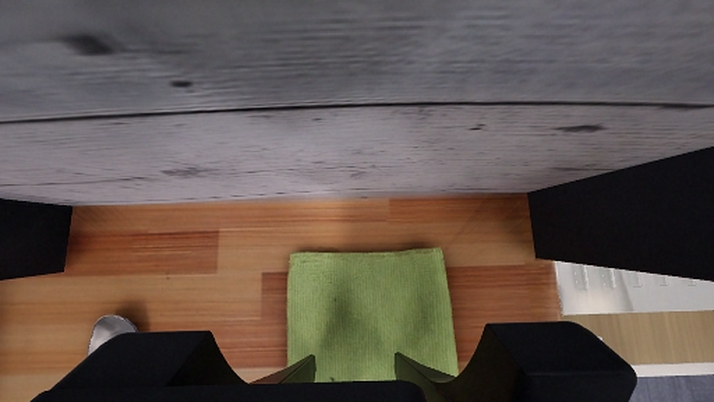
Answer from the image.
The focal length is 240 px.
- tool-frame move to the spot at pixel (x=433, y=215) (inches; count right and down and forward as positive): (+2.2, -2.7, +2.1)
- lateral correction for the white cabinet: right
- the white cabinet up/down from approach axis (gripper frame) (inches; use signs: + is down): +5.0
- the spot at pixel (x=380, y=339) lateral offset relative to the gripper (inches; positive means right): +0.6
